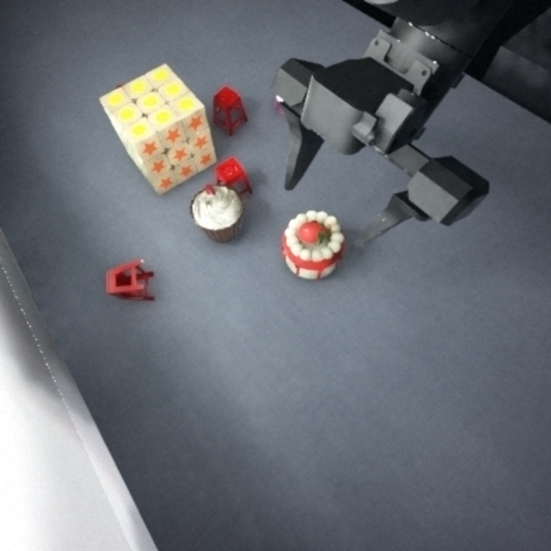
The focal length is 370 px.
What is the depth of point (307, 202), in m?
0.44
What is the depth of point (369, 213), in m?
0.43
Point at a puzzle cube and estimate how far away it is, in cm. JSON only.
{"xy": [171, 153], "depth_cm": 42.0}
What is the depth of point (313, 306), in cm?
38.9
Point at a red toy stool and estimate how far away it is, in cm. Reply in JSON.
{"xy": [115, 283], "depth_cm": 38.5}
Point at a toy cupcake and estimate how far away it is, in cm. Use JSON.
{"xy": [224, 216], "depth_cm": 37.9}
